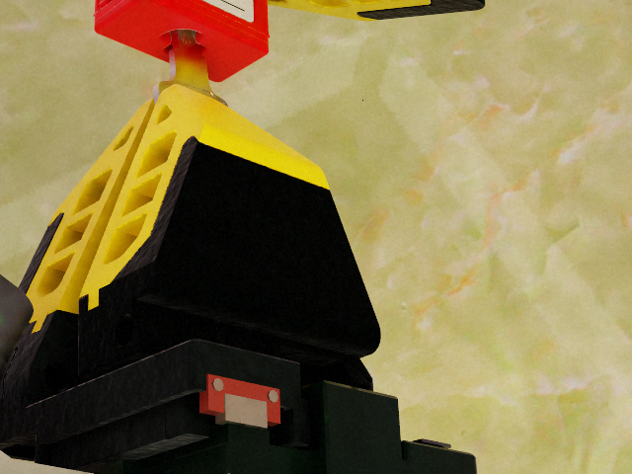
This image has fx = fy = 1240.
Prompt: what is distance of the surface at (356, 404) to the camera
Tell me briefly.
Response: Looks like 21.7 cm.

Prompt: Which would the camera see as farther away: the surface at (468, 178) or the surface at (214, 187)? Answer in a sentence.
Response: The surface at (468, 178) is farther.

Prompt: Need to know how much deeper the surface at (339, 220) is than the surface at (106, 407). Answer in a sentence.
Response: My estimate is 4.9 cm.

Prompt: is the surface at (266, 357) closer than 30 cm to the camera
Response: yep

